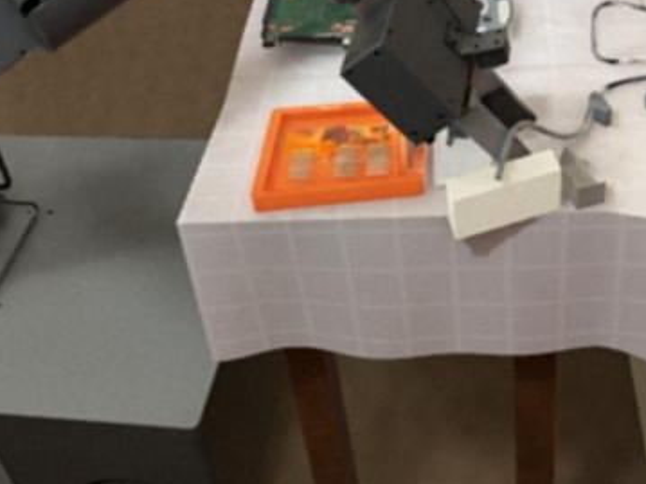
the grey adaptor located at (x=585, y=175) depth estimate: 0.832 m.
the orange tool tray located at (x=308, y=125) z-depth: 0.950 m.
sensor-to-surface at (x=360, y=103) distance: 0.948 m.
depth reading for the cream rectangular box located at (x=481, y=207): 0.815 m.
the surface at (x=168, y=315) camera range: 1.396 m.
the surface at (x=645, y=249) range from camera: 0.847 m.
